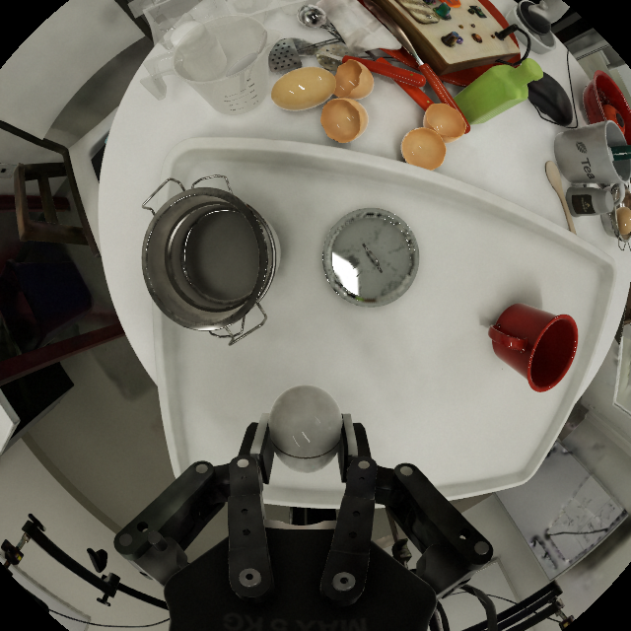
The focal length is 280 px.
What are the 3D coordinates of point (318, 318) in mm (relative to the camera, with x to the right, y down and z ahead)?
(4, 4, 283)

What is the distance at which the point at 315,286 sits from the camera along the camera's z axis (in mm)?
274

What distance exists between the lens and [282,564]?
61 millimetres

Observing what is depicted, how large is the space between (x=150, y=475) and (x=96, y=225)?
1.514 meters

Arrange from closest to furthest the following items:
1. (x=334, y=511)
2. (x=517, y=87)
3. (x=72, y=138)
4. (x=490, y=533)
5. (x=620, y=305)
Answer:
(x=517, y=87), (x=620, y=305), (x=334, y=511), (x=72, y=138), (x=490, y=533)

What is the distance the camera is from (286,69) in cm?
20.5

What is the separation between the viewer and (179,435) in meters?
0.307

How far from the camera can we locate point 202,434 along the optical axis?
32.2 centimetres

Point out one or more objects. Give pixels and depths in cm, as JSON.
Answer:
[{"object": "silver pot lid", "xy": [382, 259], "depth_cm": 26.5}, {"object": "clear measuring cup", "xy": [229, 37], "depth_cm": 15.2}, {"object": "orange egg shell halves", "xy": [418, 150], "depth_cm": 23.9}, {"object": "green bottle", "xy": [492, 96], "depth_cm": 16.4}]

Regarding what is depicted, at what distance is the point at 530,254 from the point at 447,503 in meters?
0.329

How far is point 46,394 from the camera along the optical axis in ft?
2.936

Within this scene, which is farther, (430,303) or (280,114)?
(430,303)

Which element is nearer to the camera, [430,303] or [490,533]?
[430,303]

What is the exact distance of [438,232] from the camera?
26.2 cm

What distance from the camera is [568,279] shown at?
28.0 cm

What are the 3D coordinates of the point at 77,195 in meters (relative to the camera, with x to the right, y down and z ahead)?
(-0.663, -0.333, 0.512)

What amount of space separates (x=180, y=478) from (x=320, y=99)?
0.973 feet
